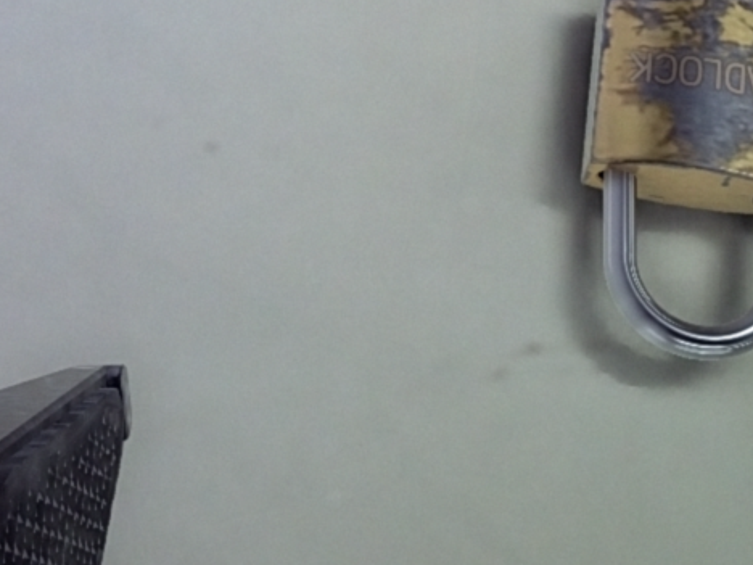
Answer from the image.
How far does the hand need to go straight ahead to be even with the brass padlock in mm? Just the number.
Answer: 59
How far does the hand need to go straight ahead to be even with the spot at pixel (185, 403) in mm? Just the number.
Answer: 36
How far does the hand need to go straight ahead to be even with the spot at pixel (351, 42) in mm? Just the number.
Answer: 69
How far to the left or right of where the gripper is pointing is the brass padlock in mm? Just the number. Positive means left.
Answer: -27
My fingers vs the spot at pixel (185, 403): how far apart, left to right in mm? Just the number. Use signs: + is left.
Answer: 28
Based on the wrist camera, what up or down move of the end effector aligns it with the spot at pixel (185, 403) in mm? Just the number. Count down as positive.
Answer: 26
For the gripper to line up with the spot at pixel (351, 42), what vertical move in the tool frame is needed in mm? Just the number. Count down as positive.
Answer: -1
